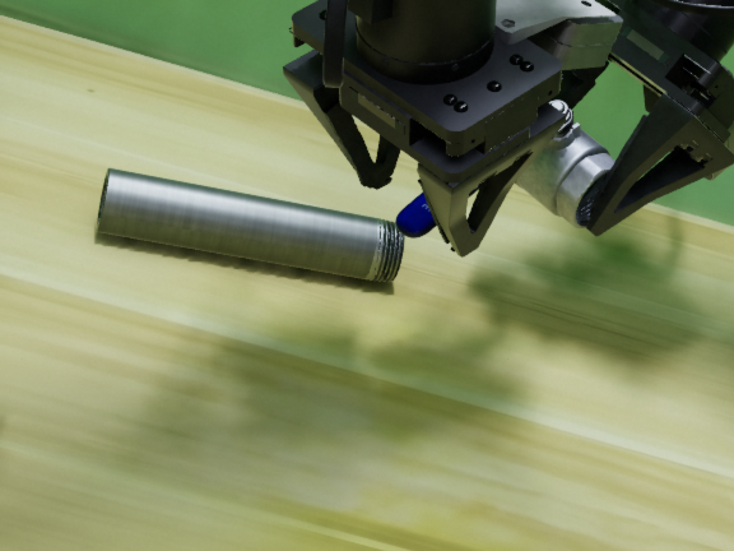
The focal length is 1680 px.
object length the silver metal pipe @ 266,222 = 151 millimetres
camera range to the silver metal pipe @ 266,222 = 830 millimetres
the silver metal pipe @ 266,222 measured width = 32 millimetres
